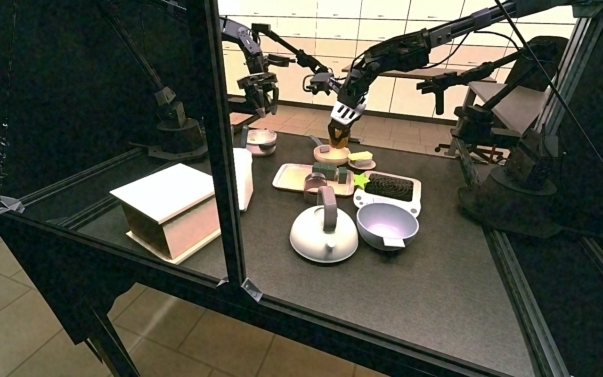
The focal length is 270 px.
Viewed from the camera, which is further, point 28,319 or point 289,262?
point 28,319

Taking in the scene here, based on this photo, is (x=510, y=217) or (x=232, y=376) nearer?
(x=510, y=217)

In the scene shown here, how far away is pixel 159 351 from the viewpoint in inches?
43.11

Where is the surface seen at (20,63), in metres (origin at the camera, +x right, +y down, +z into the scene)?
(-0.600, -0.266, 0.582)

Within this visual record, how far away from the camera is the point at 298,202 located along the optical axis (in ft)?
2.242

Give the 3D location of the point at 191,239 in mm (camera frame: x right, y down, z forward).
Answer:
(-208, 96, 517)

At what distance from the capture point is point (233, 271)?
0.404m

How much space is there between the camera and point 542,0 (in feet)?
1.372

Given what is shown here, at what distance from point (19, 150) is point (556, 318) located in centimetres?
109.7

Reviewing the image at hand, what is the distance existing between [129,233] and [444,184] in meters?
0.797

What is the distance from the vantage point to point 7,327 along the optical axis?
1.164 metres

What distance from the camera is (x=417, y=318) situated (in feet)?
1.374

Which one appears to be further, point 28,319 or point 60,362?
point 28,319

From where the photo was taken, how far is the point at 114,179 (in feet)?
2.498

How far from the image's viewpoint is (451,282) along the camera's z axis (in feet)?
1.580

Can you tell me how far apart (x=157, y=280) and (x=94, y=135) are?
22.68 inches

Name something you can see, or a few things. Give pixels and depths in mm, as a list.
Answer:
- gray bowl [384, 234]: 581 mm
- steel biscuit cutter [321, 183]: 695 mm
- white toy kettle [316, 225]: 504 mm

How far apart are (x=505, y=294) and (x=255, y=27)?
47.94 inches
